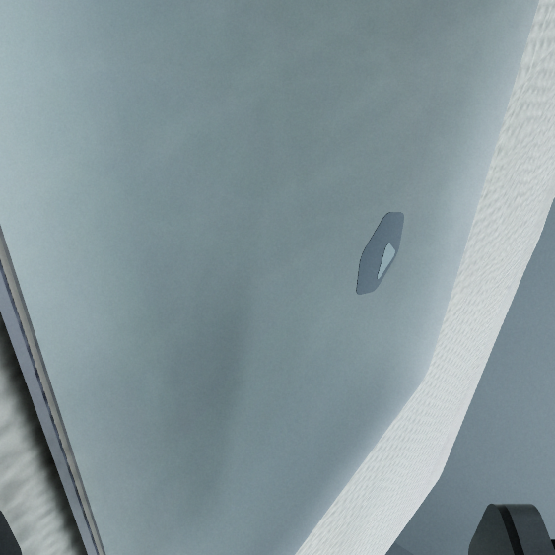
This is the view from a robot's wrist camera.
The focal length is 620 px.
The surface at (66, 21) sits 2.8 in from the camera.
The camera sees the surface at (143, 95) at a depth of 3.3 in.
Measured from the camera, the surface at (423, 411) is 17.0 in away.
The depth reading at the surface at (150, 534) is 5.4 in.
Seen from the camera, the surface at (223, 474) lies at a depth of 6.0 in.
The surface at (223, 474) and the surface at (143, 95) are 4.0 in apart.
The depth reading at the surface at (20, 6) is 2.6 in.
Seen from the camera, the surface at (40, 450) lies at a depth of 4.7 in.
